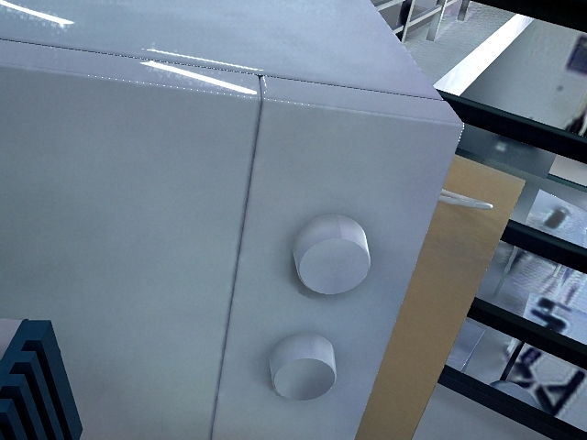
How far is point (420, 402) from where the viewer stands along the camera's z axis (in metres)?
0.483

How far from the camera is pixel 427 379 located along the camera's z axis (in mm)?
505

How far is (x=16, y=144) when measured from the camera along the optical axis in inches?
10.17

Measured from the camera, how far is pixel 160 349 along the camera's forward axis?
331 millimetres

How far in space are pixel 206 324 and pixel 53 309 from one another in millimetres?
78

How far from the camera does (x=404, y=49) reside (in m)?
0.353

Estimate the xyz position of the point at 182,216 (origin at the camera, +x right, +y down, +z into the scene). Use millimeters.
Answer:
(-52, -2, 285)

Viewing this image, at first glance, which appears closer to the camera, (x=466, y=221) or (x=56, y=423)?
(x=56, y=423)

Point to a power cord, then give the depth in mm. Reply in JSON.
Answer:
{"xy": [474, 203], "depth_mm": 659}

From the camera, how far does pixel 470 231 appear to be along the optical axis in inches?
28.28

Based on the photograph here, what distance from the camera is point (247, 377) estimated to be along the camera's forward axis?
34.8 centimetres

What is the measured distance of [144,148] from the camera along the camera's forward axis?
0.264 m

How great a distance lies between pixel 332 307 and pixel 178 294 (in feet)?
0.266

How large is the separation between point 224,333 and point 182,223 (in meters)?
0.074

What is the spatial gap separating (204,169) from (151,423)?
0.177m

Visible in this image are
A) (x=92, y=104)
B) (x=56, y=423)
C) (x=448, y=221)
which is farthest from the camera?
(x=448, y=221)

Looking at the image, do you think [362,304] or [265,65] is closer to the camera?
[265,65]

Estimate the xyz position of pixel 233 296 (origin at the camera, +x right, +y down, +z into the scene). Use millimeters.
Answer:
(-31, 40, 315)
